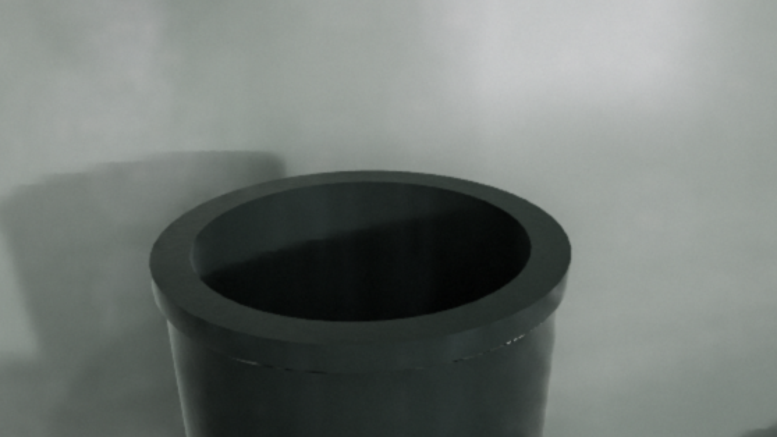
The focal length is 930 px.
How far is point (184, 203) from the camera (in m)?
0.142
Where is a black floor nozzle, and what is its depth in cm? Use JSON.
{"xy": [297, 366], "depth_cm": 7.3}
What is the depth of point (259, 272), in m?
0.103
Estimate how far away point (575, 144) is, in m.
0.151
